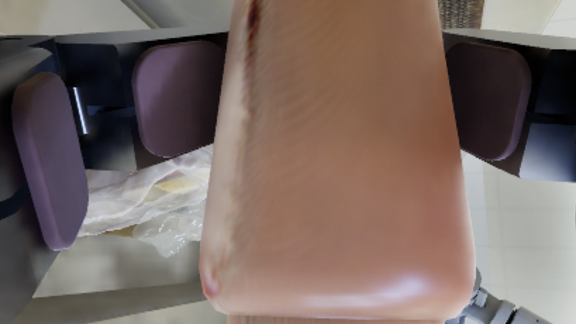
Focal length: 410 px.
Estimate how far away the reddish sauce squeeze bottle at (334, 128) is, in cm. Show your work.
Real size ≈ 5.8 cm
Edges: (215, 128), (456, 128)
Apparent size = 456 − 215 = 241 px
Distance = focal length × real size ÷ apparent size = 410 × 5.8 ÷ 241 = 9.9 cm
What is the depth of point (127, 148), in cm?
10.7
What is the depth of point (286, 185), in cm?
8.2
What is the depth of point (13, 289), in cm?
6.2
